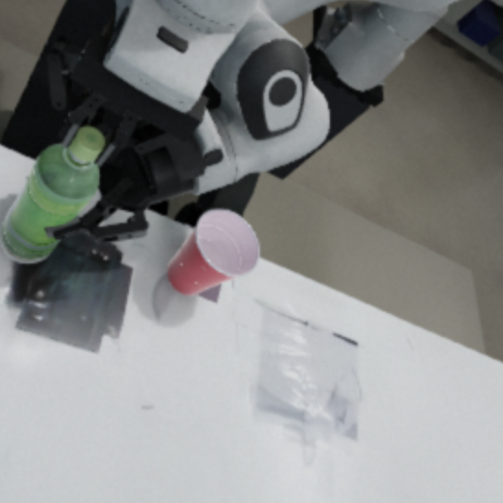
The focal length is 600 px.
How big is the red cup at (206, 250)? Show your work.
Physical span: about 12.5 cm
Edges: (167, 265), (254, 232)
Apparent span = sqrt((254 - 167)^2 + (265 - 232)^2) = 93 px
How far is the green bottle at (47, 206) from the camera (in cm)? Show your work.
Physical span: about 6.0 cm
Edges: (20, 192), (71, 219)
Apparent span = sqrt((71 - 20)^2 + (219 - 192)^2) = 58 px
Depth = focal length * physical span / apparent span = 600 * 6.0 / 58 = 62.1 cm
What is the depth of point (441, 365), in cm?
100.4
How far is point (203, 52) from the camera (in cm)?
39.5
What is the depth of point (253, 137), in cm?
65.7
